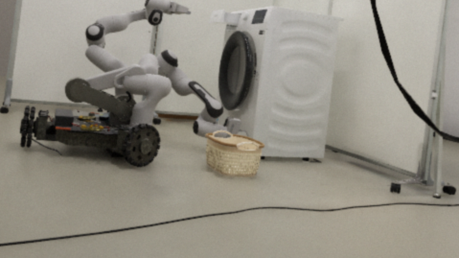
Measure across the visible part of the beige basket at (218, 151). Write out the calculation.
Actual size ~ 27.3 cm
Edges: (206, 148), (259, 162)
Apparent size = sqrt((259 - 206)**2 + (162 - 148)**2) = 55 px
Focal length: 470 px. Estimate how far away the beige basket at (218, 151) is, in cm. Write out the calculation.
Distance from the camera = focal length * actual size / apparent size = 470 * 27.3 / 55 = 233.3 cm
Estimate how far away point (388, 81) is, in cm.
258.2
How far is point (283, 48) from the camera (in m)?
2.658
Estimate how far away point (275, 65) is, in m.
2.643
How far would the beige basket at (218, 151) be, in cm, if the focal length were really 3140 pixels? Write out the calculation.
Distance from the camera = focal length * actual size / apparent size = 3140 * 27.3 / 55 = 1558.6 cm
